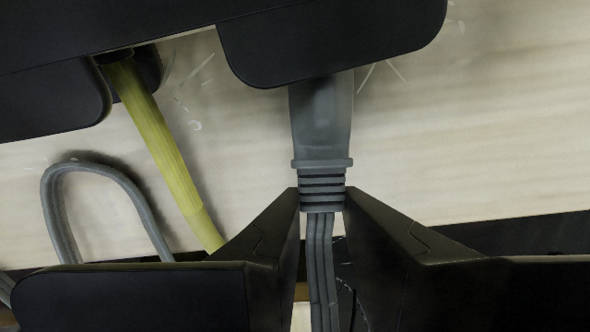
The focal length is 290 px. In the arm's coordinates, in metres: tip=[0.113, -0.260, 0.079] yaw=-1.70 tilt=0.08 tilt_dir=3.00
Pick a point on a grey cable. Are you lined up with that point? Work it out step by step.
Grey cable: pixel (58, 219)
Spot straight below the gripper: (311, 160)
Gap right in the picture ~ -0.123 m
Gap up in the picture ~ -0.024 m
Picture right, in the arm's axes = (cos(yaw), sin(yaw)) = (cos(-1.70), sin(-1.70)) = (-0.129, -0.992)
Picture up, in the arm's axes = (-sin(yaw), cos(yaw)) = (0.992, -0.129)
Move = gap right * picture right + gap up * picture up = -0.123 * (-0.129, -0.992) + (-0.024) * (0.992, -0.129) = (-0.008, 0.125) m
New position = tip + move = (0.113, -0.260) + (-0.008, 0.125) = (0.105, -0.135) m
Distance to move = sqrt((-0.008)**2 + 0.125**2) = 0.125 m
Lined up (within 0.02 m)? 0.125 >= 0.02, so no
